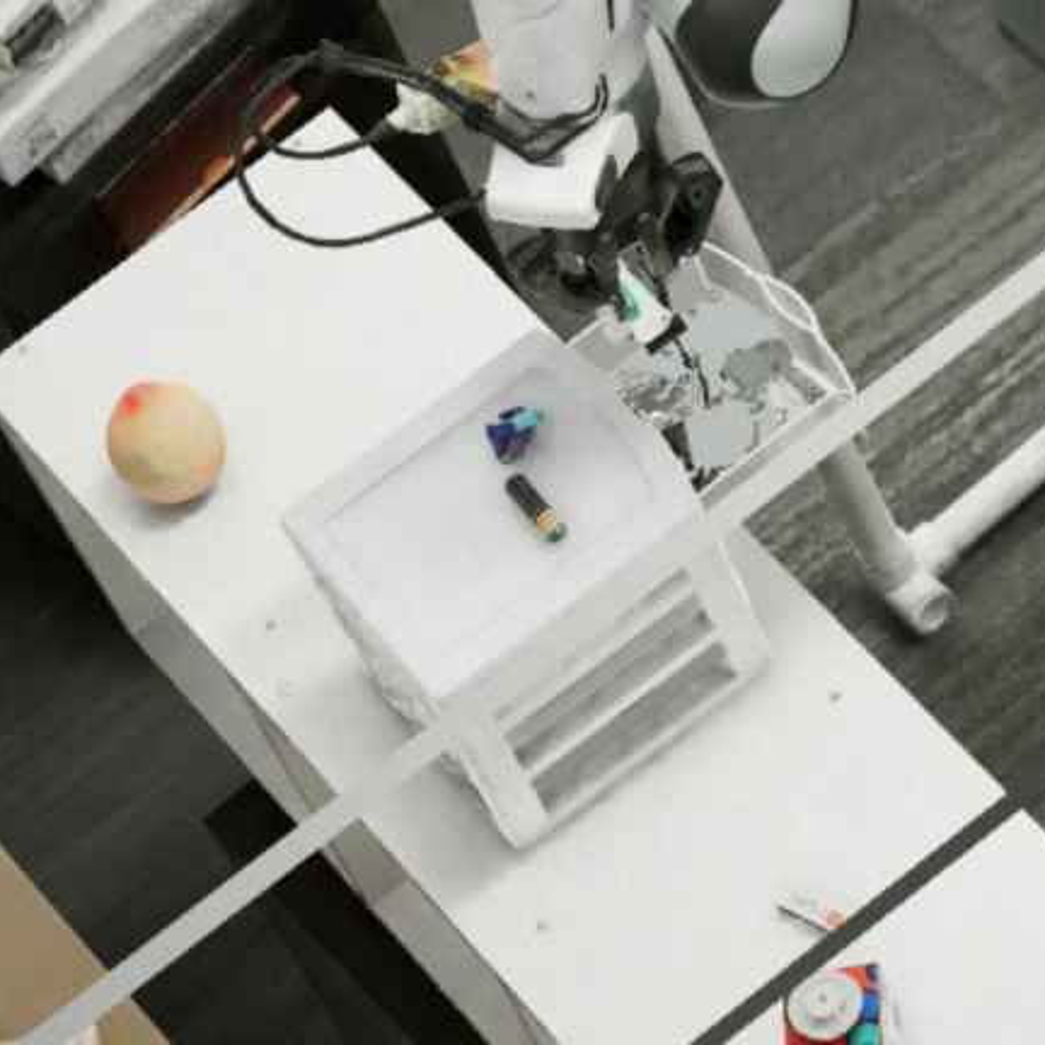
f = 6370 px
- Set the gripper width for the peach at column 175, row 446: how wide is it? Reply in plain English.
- I'd say 0.07 m.
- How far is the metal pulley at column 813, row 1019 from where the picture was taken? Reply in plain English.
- Roughly 3.61 m from the viewpoint.
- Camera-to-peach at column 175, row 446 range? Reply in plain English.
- The peach at column 175, row 446 sits about 3.96 m away.
